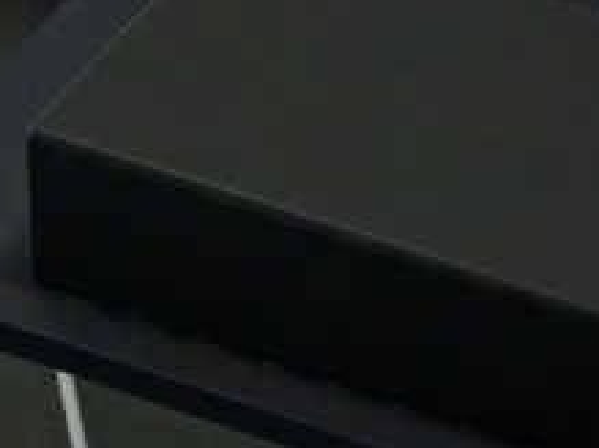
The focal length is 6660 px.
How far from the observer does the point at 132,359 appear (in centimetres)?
289.9

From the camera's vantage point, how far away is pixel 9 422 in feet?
13.595

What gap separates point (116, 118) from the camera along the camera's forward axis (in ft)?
9.487

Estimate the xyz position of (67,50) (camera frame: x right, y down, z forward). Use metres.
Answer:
(-0.108, -0.080, 3.083)

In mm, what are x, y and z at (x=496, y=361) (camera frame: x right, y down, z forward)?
(83, 59, 2823)

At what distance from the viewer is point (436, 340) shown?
2833 millimetres

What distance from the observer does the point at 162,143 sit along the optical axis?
2.877 metres

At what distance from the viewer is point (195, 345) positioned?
114.42 inches

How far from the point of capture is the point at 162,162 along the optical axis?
2.866 m

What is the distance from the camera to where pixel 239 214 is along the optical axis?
284.9cm

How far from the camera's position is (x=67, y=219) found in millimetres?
2902
